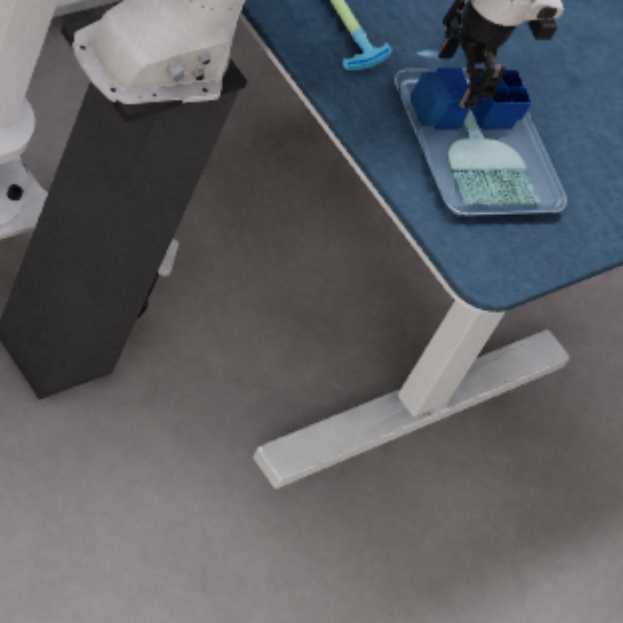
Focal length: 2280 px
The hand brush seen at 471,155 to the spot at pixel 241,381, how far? 75 cm
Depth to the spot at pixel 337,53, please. 328 cm
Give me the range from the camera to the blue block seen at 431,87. 320 cm
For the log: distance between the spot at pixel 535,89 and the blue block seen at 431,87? 24 cm
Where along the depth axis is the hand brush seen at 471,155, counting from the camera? 322 cm
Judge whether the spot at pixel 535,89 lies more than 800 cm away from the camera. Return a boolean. False
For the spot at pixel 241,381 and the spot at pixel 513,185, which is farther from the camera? The spot at pixel 241,381
